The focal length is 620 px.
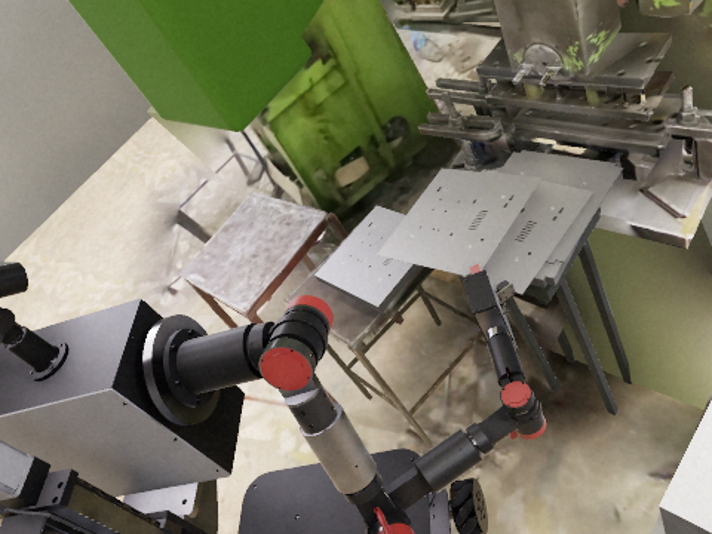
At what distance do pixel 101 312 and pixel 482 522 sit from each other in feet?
3.941

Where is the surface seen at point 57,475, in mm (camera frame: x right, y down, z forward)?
(-404, 282, 843)

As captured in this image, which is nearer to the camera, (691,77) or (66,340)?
(66,340)

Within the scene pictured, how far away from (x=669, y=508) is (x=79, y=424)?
0.862 metres

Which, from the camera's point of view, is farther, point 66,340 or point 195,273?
point 195,273

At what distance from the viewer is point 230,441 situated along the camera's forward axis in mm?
1062

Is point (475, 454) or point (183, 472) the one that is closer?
point (475, 454)

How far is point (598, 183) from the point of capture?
1.292m

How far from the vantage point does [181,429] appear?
952 mm

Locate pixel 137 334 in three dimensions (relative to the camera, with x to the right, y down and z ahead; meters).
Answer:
(-0.321, 0.099, 0.916)

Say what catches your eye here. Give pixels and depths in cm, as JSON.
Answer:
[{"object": "empty stool", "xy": [273, 226], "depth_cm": 201.8}, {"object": "grey metal plate", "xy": [463, 236], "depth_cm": 127.9}]

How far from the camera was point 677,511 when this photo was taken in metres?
0.880

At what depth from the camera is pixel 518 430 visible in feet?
3.308

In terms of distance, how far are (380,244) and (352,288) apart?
0.158 meters

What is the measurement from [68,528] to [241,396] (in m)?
0.356

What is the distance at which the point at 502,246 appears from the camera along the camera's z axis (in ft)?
4.225

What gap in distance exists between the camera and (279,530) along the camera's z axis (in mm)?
1665

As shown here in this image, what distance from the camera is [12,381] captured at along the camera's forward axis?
948mm
